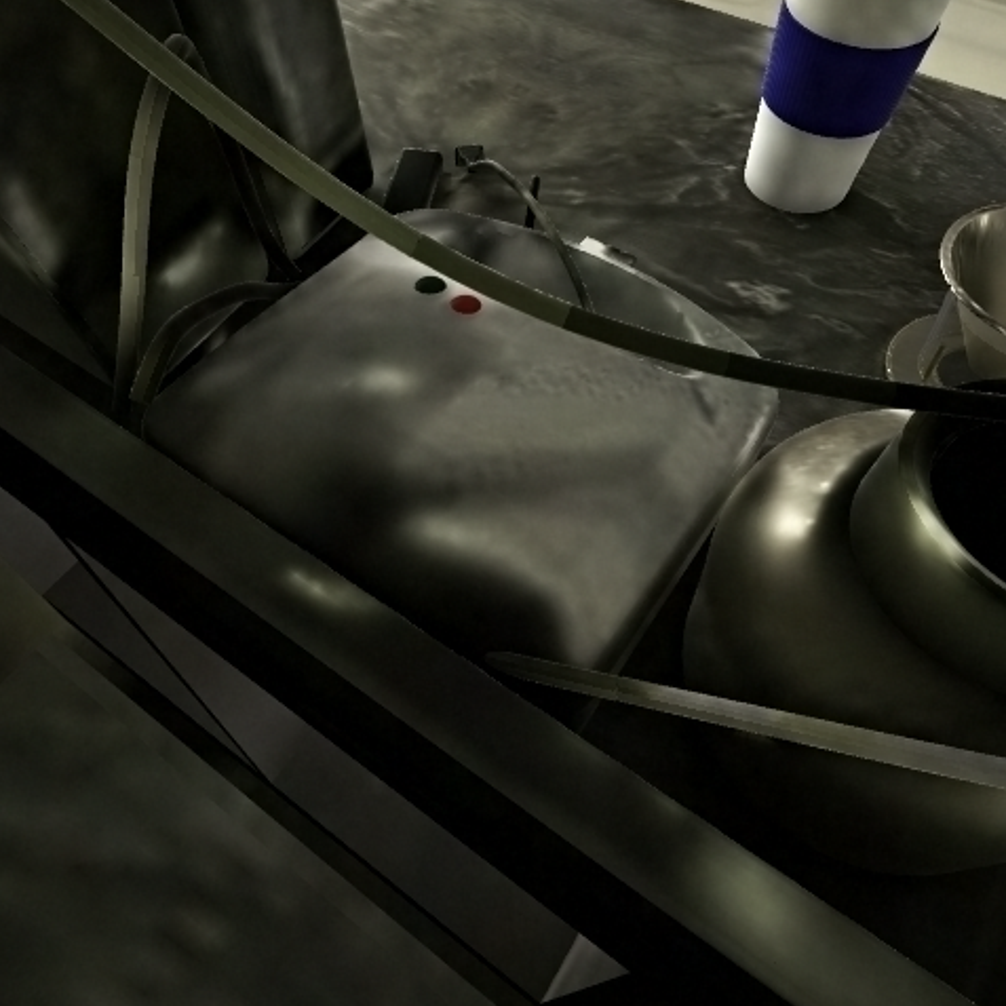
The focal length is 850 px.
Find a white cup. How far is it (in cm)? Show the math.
Pixel: (810, 142)
Edge pixels: (779, 12), (910, 81)
Span in the image = √((910 - 779)² + (81 - 12)²) = 148 px
Real span ≈ 8.4 cm
Depth = focal length × real span / span in the image = 850 × 8.4 / 148 = 48.2 cm
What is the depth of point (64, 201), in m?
0.378
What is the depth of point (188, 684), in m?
0.769
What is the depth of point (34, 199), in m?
0.362
